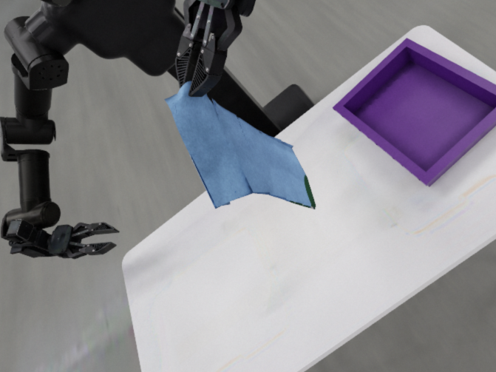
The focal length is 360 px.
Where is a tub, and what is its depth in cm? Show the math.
Pixel: (411, 123)
Opposite edges: (385, 152), (458, 65)
Size in pixels = √((458 − 385)² + (152 − 65)²) = 114 px
True size ≈ 28.0 cm
Distance = focal length × true size / size in pixels = 360 × 28.0 / 114 = 88.4 cm
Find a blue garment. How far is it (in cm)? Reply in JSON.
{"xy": [230, 165], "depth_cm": 53.8}
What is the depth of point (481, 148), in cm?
82.9
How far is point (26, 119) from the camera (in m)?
1.027
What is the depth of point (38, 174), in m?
1.053
